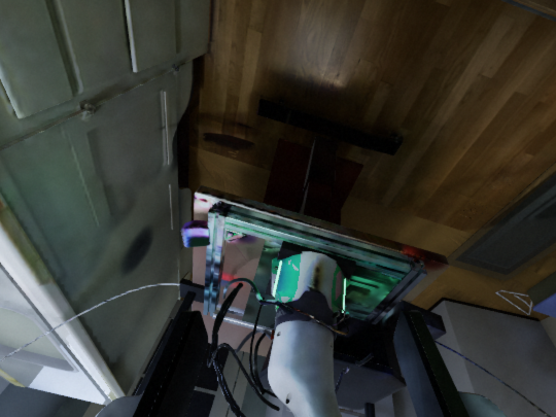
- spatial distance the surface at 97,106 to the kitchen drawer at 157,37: 270 mm
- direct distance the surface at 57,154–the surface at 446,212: 1577 mm
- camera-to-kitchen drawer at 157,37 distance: 689 mm
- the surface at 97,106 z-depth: 588 mm
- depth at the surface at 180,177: 1508 mm
